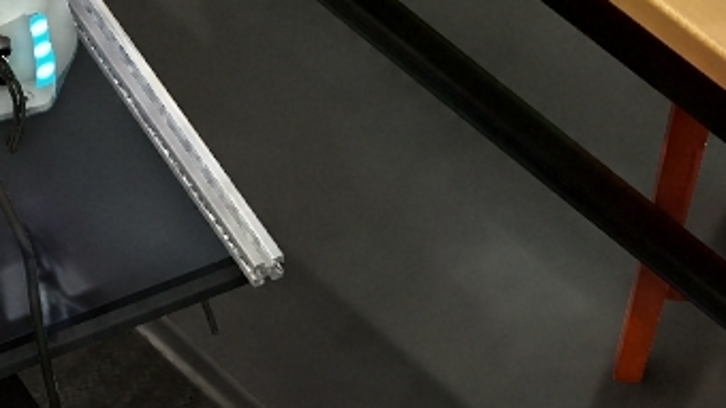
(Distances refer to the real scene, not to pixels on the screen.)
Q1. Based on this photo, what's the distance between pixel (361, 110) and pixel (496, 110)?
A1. 0.44 m

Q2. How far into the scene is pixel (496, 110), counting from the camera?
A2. 4.25 m

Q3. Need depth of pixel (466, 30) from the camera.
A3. 4.75 m

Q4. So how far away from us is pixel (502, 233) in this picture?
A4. 4.57 m

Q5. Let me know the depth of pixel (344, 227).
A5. 4.56 m

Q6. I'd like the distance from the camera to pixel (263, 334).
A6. 4.47 m

